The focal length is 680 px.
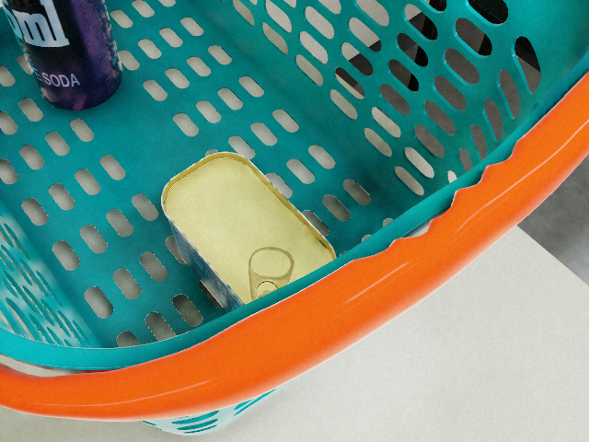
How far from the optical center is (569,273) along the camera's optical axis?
0.403 meters

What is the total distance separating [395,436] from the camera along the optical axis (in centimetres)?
35.3

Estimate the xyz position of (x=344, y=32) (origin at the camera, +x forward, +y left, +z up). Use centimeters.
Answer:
(38.4, -2.8, 10.6)

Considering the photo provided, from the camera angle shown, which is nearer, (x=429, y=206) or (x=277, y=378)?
(x=277, y=378)

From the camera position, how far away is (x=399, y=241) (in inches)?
7.45

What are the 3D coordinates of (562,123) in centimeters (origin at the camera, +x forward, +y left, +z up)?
(20.6, -8.1, 2.9)

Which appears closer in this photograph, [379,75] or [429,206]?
[429,206]

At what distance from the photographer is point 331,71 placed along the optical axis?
1.342 ft

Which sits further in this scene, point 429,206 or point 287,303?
point 429,206

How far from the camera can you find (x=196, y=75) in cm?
47.0

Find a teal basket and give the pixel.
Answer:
(505, 182)

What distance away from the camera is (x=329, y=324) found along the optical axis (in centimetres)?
17.8

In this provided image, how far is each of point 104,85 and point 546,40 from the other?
0.279 metres

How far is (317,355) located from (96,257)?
24.6 centimetres

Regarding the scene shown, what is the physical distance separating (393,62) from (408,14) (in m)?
0.108

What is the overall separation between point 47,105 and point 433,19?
26.4cm

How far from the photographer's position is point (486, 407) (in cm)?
36.2

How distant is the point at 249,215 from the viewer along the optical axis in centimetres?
35.8
